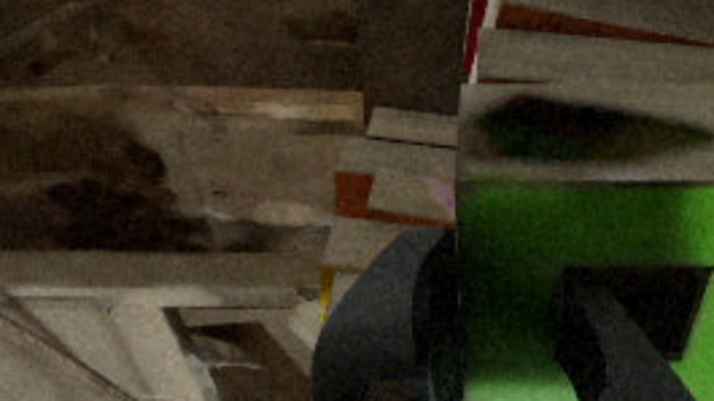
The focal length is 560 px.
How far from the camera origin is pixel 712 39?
0.182m

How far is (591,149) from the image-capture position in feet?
0.344

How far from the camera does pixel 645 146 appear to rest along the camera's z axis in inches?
4.05

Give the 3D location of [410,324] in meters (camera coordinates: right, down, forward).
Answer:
(0.010, 0.021, 0.096)

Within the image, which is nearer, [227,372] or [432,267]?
[432,267]

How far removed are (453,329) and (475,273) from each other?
14 millimetres

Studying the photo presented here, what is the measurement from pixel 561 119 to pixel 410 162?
0.241 metres

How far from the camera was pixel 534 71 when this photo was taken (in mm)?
169

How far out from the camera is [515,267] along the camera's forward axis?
0.116 m

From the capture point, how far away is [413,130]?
0.379m

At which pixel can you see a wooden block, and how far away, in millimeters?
[696, 28], 188 millimeters

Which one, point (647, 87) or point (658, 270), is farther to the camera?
point (658, 270)

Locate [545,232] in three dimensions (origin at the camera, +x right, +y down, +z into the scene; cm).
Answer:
(3.8, 0.7, 10.8)

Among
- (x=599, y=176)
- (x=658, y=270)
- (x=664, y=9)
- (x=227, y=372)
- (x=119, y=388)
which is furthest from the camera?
(x=227, y=372)

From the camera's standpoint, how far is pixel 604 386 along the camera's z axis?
0.327 feet

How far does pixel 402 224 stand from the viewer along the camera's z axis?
0.315 metres

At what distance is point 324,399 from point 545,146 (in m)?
0.062
